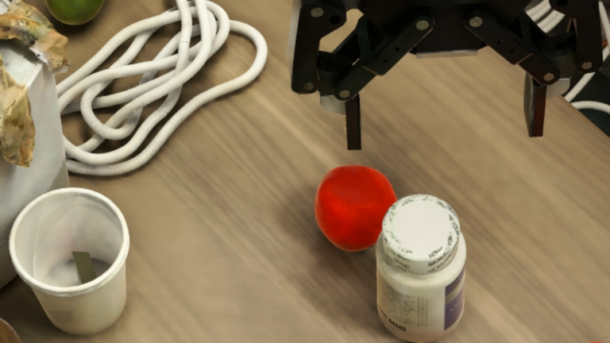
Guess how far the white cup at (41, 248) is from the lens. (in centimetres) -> That's 115 cm.
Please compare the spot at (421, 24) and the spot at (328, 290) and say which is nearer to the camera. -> The spot at (421, 24) sits closer.
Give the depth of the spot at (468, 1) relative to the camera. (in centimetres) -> It's roughly 98 cm from the lens.
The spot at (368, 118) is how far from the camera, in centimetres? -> The depth is 122 cm.
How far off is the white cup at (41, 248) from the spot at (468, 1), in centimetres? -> Roughly 30 cm.
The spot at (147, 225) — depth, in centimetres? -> 119 cm.
